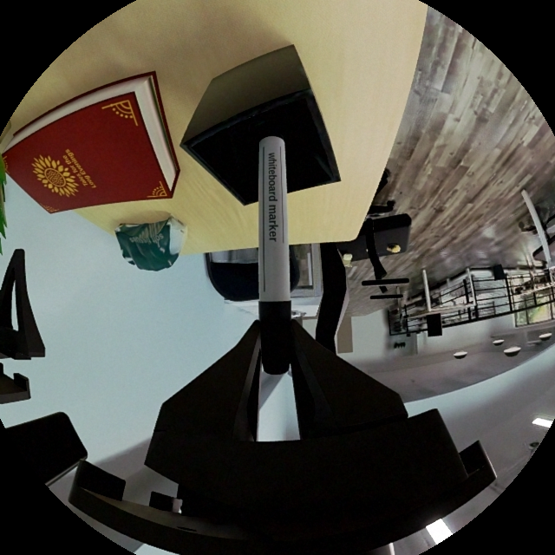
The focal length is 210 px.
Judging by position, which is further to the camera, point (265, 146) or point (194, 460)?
point (265, 146)

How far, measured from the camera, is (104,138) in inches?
5.47

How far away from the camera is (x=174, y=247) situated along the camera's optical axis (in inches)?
16.52

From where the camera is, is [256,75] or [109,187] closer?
[256,75]

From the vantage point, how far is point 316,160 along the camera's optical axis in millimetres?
163

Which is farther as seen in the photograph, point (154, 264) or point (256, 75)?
point (154, 264)

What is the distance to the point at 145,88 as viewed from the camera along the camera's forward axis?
0.122 meters

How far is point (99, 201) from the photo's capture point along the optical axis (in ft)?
0.774

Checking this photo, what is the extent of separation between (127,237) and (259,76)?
0.420 metres

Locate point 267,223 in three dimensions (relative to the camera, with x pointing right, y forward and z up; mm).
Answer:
(-5, 107, 28)

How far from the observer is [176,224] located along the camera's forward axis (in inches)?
16.07

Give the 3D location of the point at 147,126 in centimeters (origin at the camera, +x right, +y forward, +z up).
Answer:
(-13.5, 15.5, 15.7)

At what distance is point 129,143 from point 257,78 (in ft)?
0.496

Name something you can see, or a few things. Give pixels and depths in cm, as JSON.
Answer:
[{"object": "black pen holder", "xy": [272, 75], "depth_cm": 9.9}, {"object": "marker", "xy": [278, 304], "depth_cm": 10.3}, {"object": "thick red book", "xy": [103, 139], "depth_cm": 13.9}]

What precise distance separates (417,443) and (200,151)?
17.9cm

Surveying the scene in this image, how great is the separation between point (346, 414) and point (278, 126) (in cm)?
25.2

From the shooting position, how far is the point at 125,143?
0.510 ft

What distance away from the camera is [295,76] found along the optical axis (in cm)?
8.8
